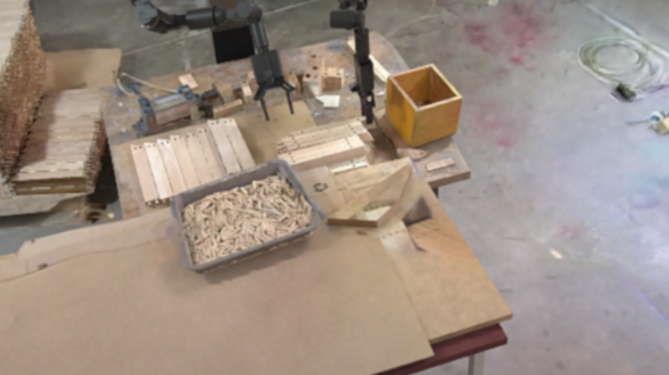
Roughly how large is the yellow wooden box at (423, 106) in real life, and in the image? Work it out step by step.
Physical size ≈ 25.6 cm
Edges: (411, 69), (435, 140)
Size in pixels = √((435 - 411)² + (140 - 69)²) = 75 px
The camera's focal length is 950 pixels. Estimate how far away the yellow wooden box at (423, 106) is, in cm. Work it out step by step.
Depth = focal length · physical size / size in pixels = 950 · 25.6 / 75 = 324.3 cm
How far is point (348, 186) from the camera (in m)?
2.93
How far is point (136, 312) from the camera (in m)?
2.55
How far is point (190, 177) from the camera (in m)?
3.05
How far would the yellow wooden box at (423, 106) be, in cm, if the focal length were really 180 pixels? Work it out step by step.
Depth = focal length · physical size / size in pixels = 180 · 25.6 / 75 = 61.4 cm
